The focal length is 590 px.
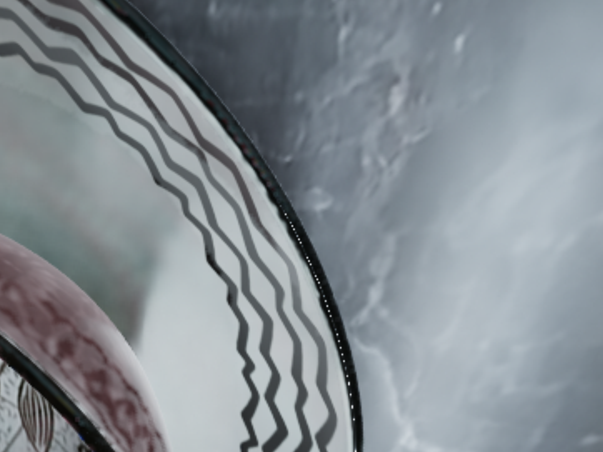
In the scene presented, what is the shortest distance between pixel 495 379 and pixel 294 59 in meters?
0.09

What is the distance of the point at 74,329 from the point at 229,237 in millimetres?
33

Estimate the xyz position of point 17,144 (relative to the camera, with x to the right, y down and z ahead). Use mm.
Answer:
(-58, -17, 116)

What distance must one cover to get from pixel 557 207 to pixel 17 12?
106mm

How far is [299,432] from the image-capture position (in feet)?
0.37

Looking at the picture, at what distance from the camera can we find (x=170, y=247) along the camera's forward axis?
118mm

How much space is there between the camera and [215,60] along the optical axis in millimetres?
120

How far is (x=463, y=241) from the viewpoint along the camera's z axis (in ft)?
0.43

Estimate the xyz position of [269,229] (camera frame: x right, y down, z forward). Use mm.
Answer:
(-5, 1, 89)

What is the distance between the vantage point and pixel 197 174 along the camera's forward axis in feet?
0.32

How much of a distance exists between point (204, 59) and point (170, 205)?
31 mm

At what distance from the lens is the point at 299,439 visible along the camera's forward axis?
4.45 inches

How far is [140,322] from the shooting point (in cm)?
13.2

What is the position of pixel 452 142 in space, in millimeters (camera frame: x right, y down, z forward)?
(29, -16, 125)

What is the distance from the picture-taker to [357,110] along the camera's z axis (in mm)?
123

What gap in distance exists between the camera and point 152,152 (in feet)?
0.33
